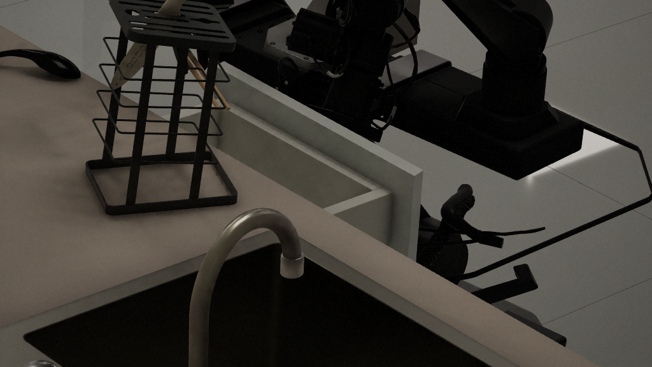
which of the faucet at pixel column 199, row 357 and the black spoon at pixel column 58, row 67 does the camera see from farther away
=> the black spoon
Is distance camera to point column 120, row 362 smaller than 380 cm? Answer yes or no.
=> yes
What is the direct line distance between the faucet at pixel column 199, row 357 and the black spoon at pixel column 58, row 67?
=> 93 cm
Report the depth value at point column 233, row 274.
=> 283 cm
